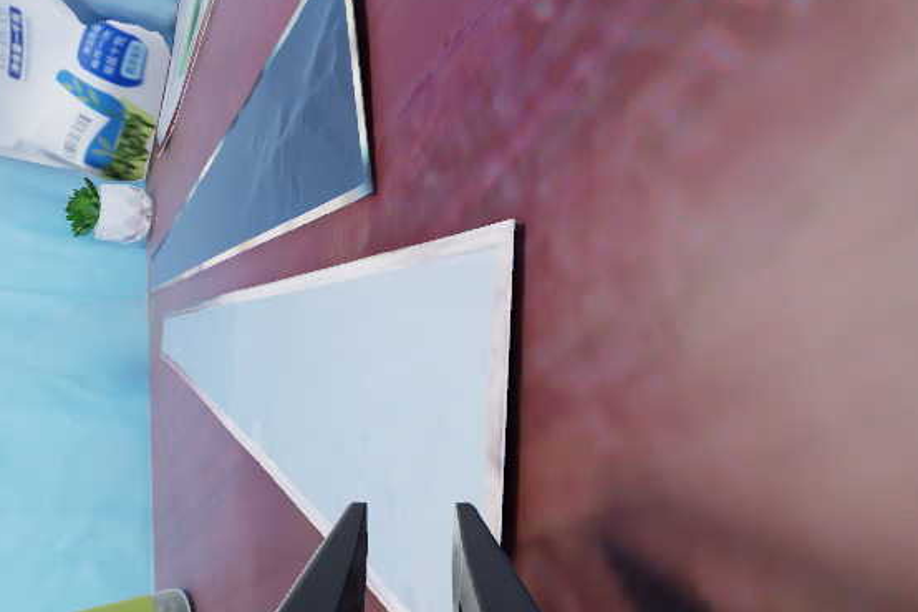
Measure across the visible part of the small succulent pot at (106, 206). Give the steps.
True span ≈ 5.7 cm
Opposite edges: (104, 240), (112, 184)
Span in the image = √((112 - 104)² + (240 - 184)²) = 57 px
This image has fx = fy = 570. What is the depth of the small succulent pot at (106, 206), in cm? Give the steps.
Distance from the camera = focal length × true span / span in the image = 570 × 5.7 / 57 = 57.0 cm
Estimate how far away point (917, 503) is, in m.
0.078
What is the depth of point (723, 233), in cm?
10.2
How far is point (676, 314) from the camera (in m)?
0.108
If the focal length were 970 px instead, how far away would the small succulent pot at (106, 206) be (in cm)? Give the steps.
Distance from the camera = focal length × true span / span in the image = 970 × 5.7 / 57 = 97.0 cm
